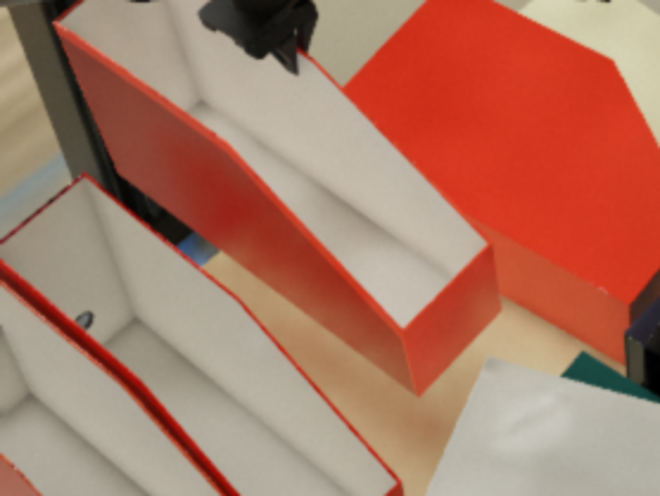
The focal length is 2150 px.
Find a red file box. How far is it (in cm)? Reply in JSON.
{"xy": [385, 221], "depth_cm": 202.1}
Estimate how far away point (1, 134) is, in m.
3.28
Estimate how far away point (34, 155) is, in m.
3.25
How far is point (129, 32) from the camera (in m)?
1.98
